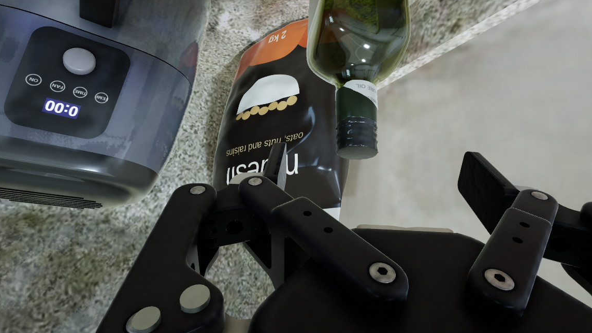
<question>If you want to line up with the air fryer near (76, 128), is it a left or a right move?</question>
<answer>Left.</answer>
<question>If you want to line up with point (583, 96), is it a left or a right move?</question>
<answer>Right.</answer>
<question>If you want to line up with point (63, 121), is it a left or a right move?</question>
<answer>Left.</answer>
<question>If you want to line up with point (69, 171), is it a left or a right move?</question>
<answer>Left.</answer>
<question>How far forward is the air fryer near (76, 128), measured from the fingertips along where the gripper points, in cm?</question>
<answer>Roughly 12.0 cm.</answer>
<question>How far forward must the end effector still travel before its fingertips draw even with the dark green bottle near (364, 32), in cm?</question>
<answer>Roughly 8.3 cm.</answer>
<question>From the camera's perspective on the wrist, up or down to point at the dark green bottle near (364, 32)?</question>
<answer>Up.</answer>
